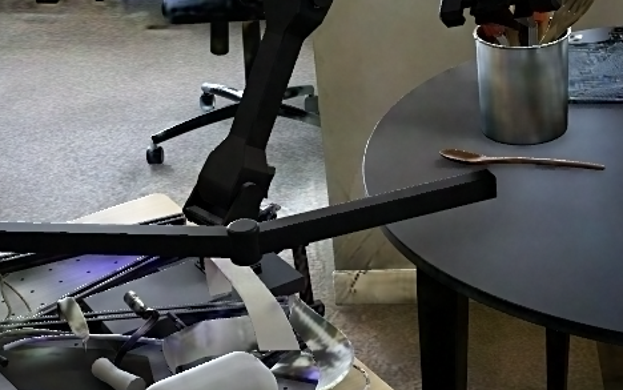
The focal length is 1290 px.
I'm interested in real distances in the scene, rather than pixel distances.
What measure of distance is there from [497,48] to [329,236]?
0.988m

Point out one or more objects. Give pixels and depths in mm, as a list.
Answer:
- off-white cylinder (117, 380): 1451 mm
- brown wooden slotted spoon (559, 19): 1839 mm
- small brown wooden spoon (447, 153): 1886 mm
- metal utensil holder (539, 96): 1876 mm

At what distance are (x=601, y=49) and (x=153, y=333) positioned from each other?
1.035 m

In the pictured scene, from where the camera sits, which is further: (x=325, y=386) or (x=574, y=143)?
(x=574, y=143)

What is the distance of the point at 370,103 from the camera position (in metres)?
2.767

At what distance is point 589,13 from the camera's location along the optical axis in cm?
262.4

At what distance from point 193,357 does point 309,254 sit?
175.2cm

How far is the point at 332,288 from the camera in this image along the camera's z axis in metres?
3.068

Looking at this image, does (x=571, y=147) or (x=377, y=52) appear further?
(x=377, y=52)

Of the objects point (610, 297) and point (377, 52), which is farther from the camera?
point (377, 52)

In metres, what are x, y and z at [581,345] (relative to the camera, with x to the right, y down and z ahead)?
(0.577, 0.322, 2.761)

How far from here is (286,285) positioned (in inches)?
63.48

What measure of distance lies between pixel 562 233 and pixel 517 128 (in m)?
0.277

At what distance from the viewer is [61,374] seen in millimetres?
1510

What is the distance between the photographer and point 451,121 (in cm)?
201.7

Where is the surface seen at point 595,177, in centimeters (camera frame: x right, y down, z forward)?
(39.8, -2.4, 180.2)

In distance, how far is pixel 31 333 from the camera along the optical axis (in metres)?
1.548

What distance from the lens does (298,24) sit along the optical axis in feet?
5.142
